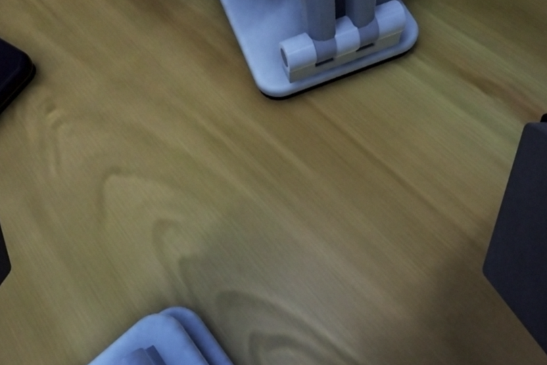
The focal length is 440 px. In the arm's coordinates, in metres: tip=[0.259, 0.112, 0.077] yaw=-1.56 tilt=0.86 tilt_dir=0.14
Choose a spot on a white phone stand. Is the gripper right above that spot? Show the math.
White phone stand: at (305, 11)
Going straight down, the gripper lands at: (280, 286)
Offset right in the image ≈ 0.013 m
Offset up in the image ≈ 0.084 m
Image right, in the arm's axes = (cos(yaw), sin(yaw)) = (cos(-1.56), sin(-1.56)) = (0.011, -1.000)
Image up, in the arm's axes = (-sin(yaw), cos(yaw)) = (1.000, 0.011)
Move = offset right * image right + offset up * image up = 0.013 * (0.011, -1.000) + 0.084 * (1.000, 0.011) = (0.084, -0.012) m
Target = tip + move = (0.259, 0.112) + (0.084, -0.012) = (0.343, 0.100) m
Length of the move = sqrt(0.084^2 + (-0.012)^2) = 0.085 m
Lined up (within 0.02 m)? 0.085 >= 0.02, so no
